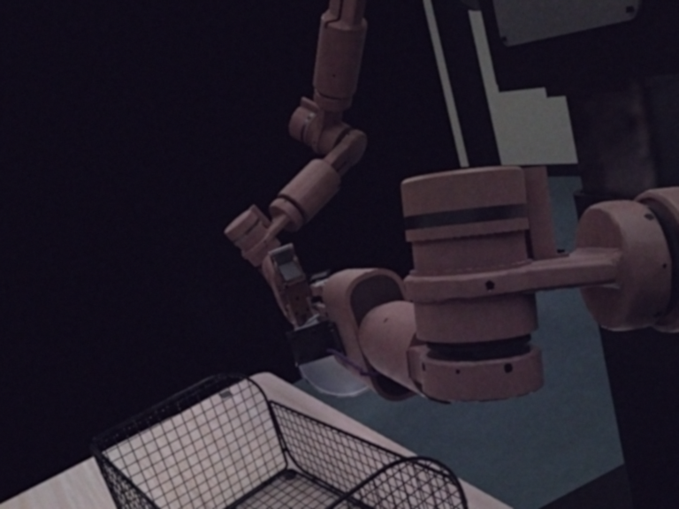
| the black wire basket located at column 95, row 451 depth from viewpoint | 0.7 m |
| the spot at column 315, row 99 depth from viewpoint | 1.2 m |
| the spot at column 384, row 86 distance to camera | 2.3 m |
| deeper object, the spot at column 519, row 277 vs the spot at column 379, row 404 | The spot at column 379, row 404 |
